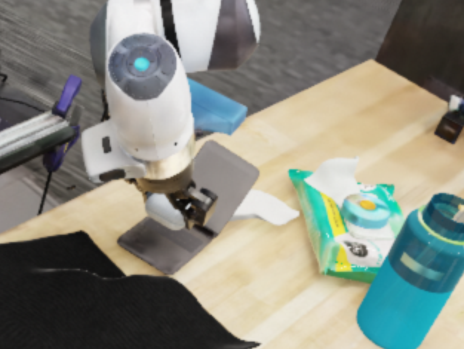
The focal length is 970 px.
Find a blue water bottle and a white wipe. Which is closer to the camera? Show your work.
Blue water bottle: at (443, 259), depth: about 115.8 cm
White wipe: at (266, 204), depth: about 139.3 cm
Comparison: 115.8 < 139.3
Closer: blue water bottle
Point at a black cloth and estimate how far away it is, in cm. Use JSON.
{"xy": [43, 321], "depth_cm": 111.6}
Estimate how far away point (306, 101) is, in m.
1.752
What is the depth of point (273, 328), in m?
1.237
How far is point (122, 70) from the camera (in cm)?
98.1
